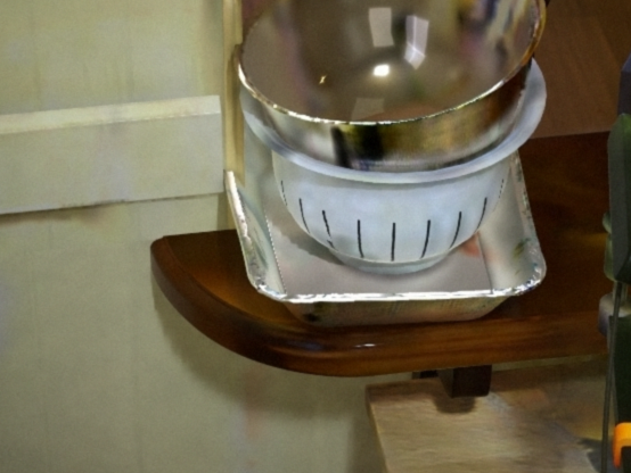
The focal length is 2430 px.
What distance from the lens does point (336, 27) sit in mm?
2164

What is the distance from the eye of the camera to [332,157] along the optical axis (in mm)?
2004

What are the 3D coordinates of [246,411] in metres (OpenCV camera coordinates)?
(-0.066, 0.168, 2.334)

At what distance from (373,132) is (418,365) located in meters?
0.24

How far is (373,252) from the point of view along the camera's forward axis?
6.819 feet

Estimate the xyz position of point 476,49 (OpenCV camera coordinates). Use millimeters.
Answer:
(142, -165, 2149)

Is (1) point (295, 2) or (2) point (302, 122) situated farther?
(1) point (295, 2)

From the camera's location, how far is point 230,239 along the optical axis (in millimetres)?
2183

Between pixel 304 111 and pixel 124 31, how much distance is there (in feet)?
0.63

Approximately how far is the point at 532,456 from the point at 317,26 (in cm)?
43.1

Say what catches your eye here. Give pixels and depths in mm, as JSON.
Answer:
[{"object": "white bowl", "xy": [420, 223], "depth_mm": 2048}]

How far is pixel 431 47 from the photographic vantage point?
85.49 inches

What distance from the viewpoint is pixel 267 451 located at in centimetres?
237.2

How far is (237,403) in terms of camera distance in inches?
91.58

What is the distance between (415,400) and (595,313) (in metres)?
0.22

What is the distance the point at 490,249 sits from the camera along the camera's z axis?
2.15 m

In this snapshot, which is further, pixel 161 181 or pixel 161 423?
pixel 161 423

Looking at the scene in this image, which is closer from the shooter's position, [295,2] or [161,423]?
[295,2]
